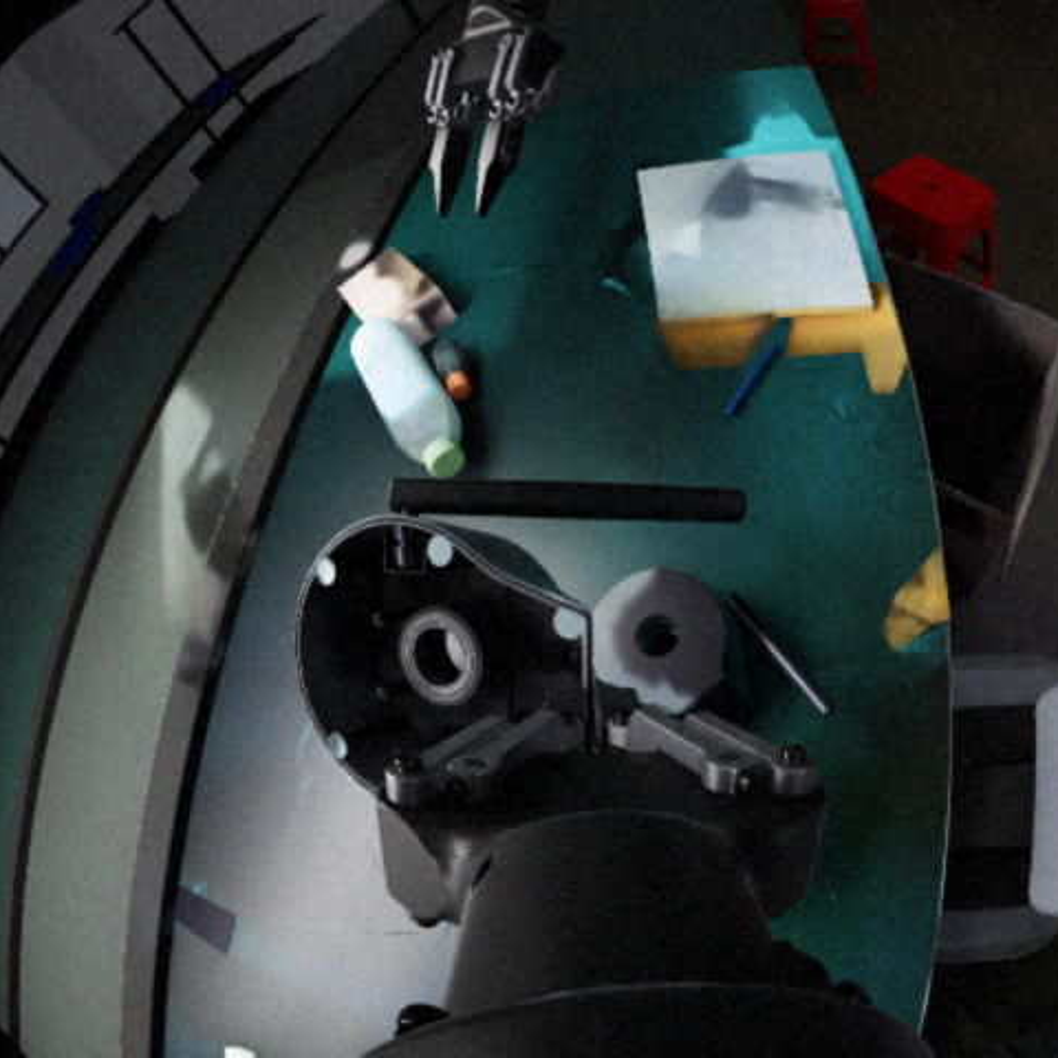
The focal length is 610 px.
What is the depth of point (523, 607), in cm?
26.9
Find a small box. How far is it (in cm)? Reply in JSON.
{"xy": [411, 307], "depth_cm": 77.0}
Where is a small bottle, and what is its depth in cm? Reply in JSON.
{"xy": [444, 360], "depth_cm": 72.9}
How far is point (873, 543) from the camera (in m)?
0.496
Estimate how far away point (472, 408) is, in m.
0.728
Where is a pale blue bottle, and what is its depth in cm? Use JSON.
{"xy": [413, 391], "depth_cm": 66.1}
